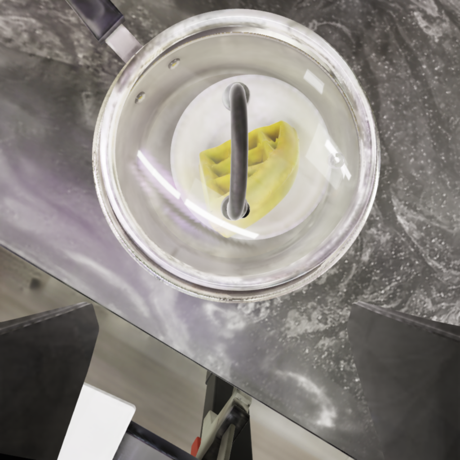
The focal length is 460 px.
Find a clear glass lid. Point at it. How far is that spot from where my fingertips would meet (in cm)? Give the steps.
Where the fingertips would meet: pixel (222, 314), depth ≈ 13.2 cm
Clear glass lid: pixel (281, 114), depth ≈ 25.7 cm
Forward = object depth - fingertip depth = 25.7 - 13.2 = 12.5 cm
Right of the fingertips ≈ 3.1 cm
Down from the fingertips ≈ -8.9 cm
Straight-line distance = sqrt(forward^2 + right^2 + down^2) = sqrt(12.5^2 + 3.1^2 + (-8.9)^2) = 15.7 cm
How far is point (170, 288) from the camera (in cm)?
38.8
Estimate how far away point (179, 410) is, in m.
1.50
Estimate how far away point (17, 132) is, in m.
0.38
